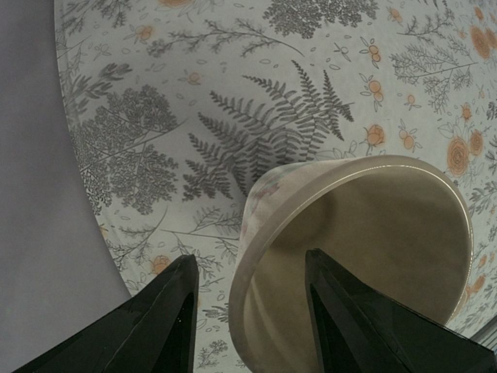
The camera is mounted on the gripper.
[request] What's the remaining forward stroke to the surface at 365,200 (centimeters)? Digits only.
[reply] 4.5
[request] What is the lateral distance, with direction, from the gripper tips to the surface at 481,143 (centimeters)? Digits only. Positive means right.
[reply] +27.6
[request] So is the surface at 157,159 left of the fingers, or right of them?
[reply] left
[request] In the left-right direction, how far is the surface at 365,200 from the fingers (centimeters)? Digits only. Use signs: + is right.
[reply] +6.9
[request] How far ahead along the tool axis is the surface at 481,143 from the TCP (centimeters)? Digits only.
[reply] 12.7
